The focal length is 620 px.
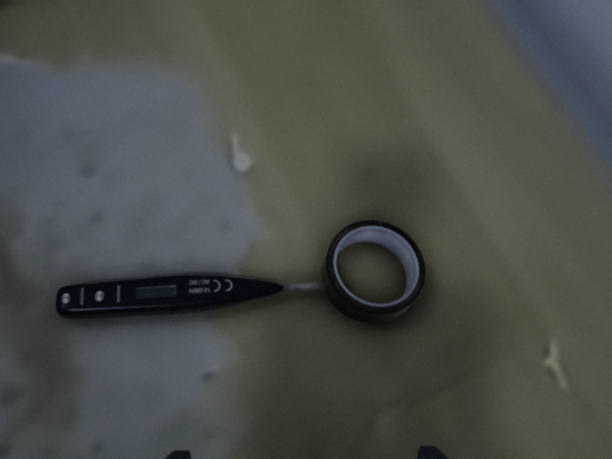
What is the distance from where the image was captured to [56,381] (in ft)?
0.913

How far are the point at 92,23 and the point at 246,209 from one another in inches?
5.96

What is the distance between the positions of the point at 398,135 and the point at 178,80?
0.435 ft

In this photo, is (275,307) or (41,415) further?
(275,307)

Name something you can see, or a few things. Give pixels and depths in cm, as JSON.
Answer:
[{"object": "tape roll", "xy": [345, 304], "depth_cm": 30.0}, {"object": "black voltage tester pen", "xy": [88, 305], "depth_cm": 28.2}]

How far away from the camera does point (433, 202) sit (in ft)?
1.141

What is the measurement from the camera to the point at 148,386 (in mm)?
283

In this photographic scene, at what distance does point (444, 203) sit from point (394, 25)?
13.2cm

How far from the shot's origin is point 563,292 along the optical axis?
33.5 centimetres

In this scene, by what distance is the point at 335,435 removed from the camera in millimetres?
285

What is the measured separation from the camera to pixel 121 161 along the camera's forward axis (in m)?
0.330

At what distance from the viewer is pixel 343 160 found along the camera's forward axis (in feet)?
1.152

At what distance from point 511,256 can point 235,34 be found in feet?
0.691

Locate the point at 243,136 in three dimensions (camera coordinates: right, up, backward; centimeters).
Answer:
(-3.5, 5.2, -34.8)

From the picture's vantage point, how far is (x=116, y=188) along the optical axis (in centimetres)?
32.3

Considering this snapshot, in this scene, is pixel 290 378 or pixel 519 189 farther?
pixel 519 189

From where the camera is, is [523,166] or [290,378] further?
[523,166]

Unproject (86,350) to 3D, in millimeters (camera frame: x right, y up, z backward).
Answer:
(-101, -56, -286)
